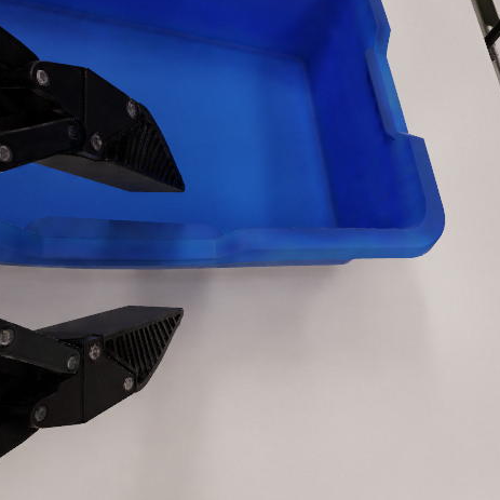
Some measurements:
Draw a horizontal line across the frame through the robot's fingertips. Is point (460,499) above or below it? below
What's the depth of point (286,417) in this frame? approx. 23.9 cm
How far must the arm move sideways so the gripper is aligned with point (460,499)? right by 15.0 cm
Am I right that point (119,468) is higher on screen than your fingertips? no
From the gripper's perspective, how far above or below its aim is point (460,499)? down by 14.7 cm
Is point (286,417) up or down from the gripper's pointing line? down
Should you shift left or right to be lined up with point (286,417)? right
